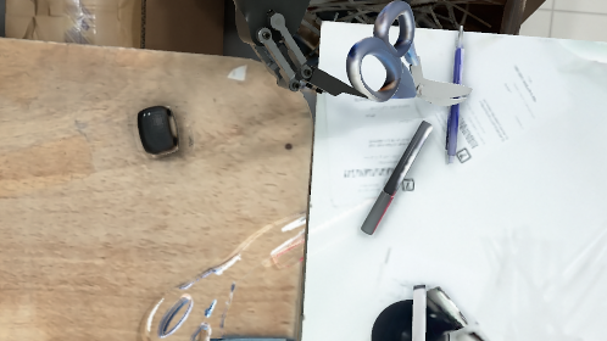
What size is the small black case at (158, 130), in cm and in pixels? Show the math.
True span: about 5.2 cm
Opposite edges: (153, 106), (163, 154)
Span in the image = sqrt((163 - 153)^2 + (154 - 106)^2) = 49 px
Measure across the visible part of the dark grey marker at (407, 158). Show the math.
True span: about 8.6 cm
Opposite edges: (388, 193), (428, 123)
Span in the image = sqrt((428 - 388)^2 + (193 - 123)^2) = 81 px
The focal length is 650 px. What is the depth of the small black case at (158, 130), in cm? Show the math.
Depth = focal length * true span / span in the image = 650 * 5.2 / 49 = 69.0 cm
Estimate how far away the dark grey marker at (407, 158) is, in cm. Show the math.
Depth = focal length * true span / span in the image = 650 * 8.6 / 81 = 69.0 cm
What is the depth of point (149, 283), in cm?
73.8
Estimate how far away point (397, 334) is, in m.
0.72
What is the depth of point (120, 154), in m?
0.72
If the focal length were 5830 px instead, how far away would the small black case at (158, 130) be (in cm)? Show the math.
Depth = focal length * true span / span in the image = 5830 * 5.2 / 49 = 618.7 cm
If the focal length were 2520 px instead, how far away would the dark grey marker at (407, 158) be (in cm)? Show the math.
Depth = focal length * true span / span in the image = 2520 * 8.6 / 81 = 267.6 cm
